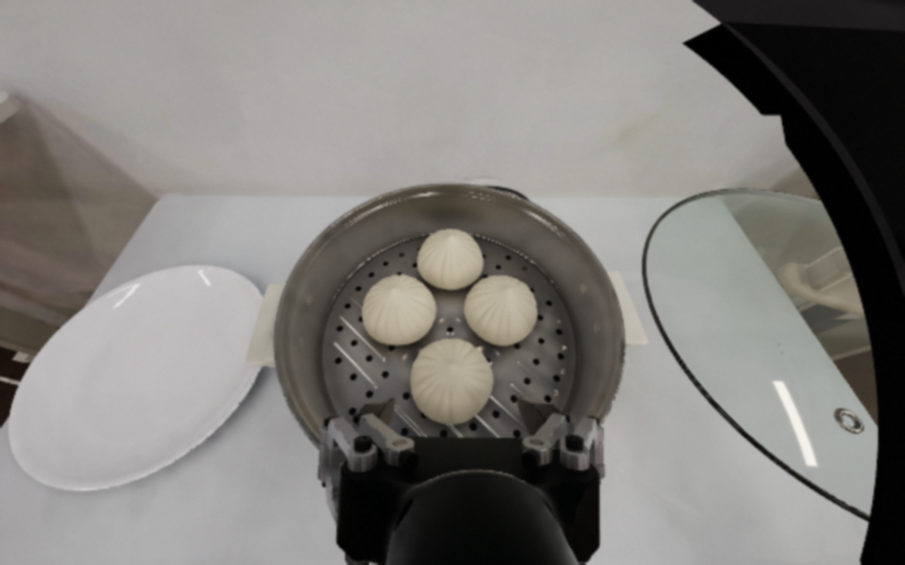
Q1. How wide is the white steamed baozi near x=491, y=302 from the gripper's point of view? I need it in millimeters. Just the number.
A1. 74

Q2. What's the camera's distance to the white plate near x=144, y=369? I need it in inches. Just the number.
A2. 17.3

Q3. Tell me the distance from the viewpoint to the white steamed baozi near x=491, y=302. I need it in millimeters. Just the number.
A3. 302

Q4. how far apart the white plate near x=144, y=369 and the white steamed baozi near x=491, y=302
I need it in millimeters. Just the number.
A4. 507

